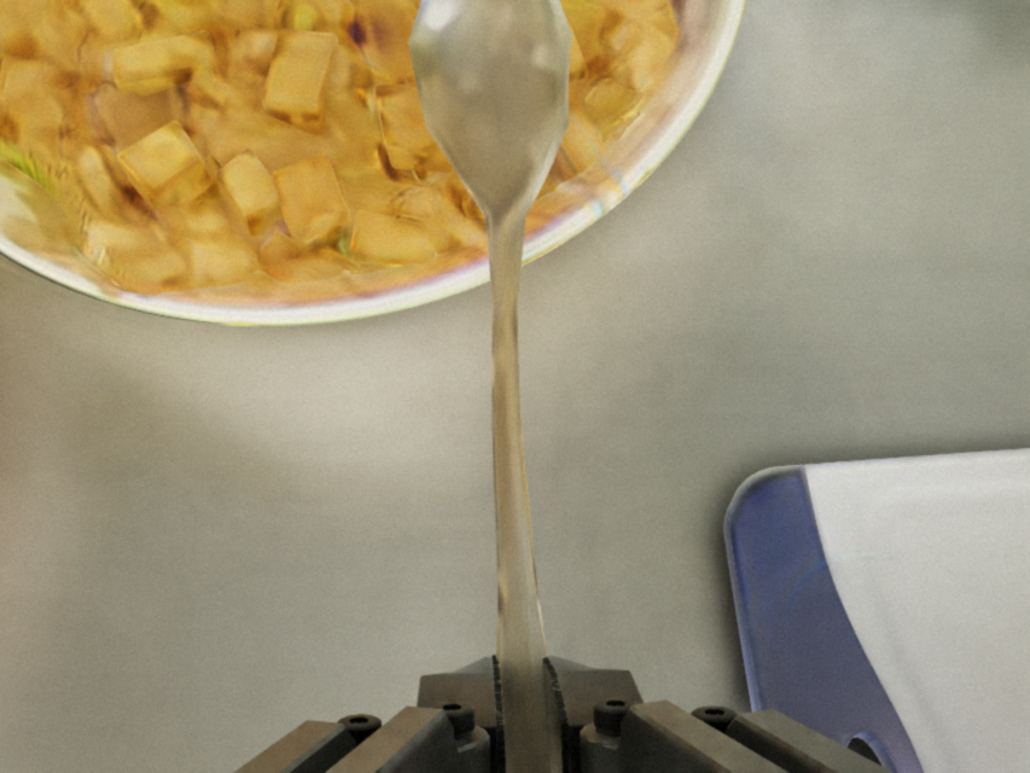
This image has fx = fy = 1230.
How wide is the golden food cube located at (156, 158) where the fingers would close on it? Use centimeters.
1.9 centimeters.
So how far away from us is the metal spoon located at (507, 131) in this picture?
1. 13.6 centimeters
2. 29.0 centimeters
2
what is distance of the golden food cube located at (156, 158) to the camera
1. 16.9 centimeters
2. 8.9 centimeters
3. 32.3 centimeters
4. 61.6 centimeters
3
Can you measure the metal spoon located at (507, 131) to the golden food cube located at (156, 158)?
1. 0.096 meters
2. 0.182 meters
1
